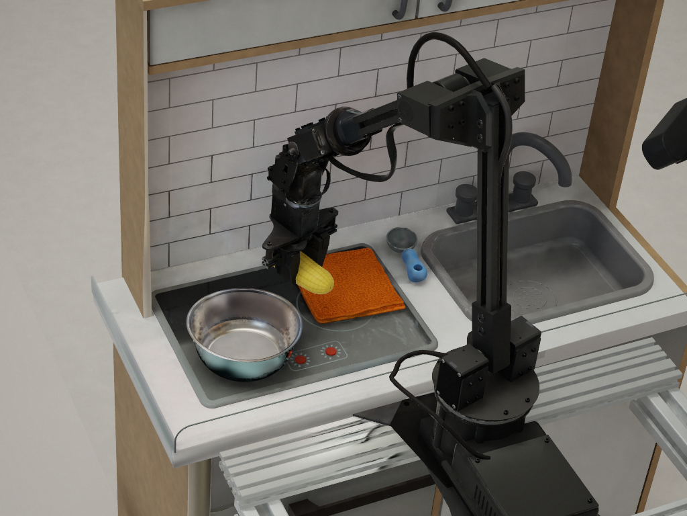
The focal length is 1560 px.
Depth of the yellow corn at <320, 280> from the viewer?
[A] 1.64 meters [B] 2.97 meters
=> A
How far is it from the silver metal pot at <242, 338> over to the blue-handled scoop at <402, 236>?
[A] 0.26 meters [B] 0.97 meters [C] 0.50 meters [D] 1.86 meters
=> A
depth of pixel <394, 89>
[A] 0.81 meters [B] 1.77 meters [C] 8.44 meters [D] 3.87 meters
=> B
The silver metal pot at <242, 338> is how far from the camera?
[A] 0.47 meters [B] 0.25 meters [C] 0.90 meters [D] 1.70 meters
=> D
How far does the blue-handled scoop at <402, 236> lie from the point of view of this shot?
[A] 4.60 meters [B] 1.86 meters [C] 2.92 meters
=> B
